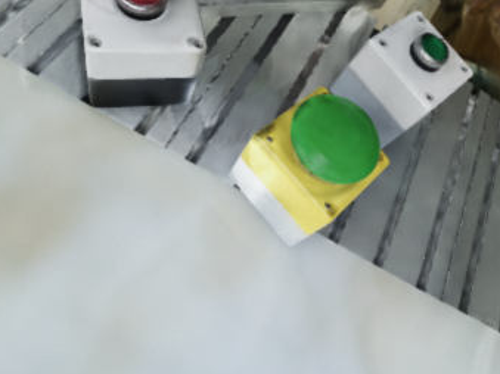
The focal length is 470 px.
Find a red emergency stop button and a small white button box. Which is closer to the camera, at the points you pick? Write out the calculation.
Red emergency stop button: pixel (148, 2), depth ≈ 27.1 cm
Small white button box: pixel (396, 59), depth ≈ 34.4 cm
Depths: 27.1 < 34.4
Answer: red emergency stop button
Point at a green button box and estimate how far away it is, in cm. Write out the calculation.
Location: (331, 131)
Opposite edges: (275, 119), (348, 204)
Apparent span = √((348 - 275)² + (204 - 119)²) = 112 px
Physical span ≈ 7.0 cm
Depth = focal length × physical span / apparent span = 470 × 7.0 / 112 = 29.4 cm
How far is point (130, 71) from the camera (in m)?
0.288
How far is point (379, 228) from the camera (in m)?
0.367
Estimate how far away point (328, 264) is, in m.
0.337
